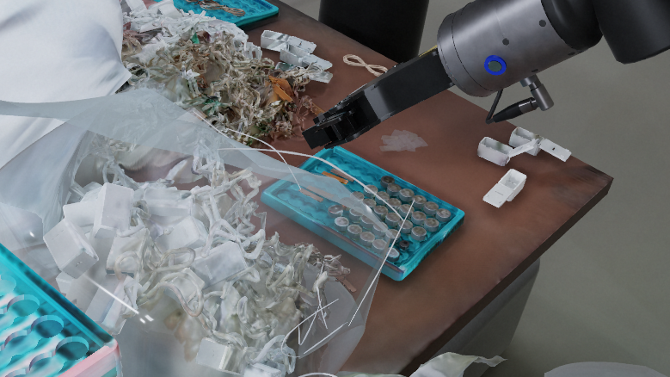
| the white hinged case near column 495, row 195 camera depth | 63cm |
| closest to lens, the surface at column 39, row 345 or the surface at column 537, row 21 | The surface at column 39, row 345 |
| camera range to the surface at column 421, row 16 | 95cm |
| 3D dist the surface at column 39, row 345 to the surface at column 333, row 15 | 69cm |
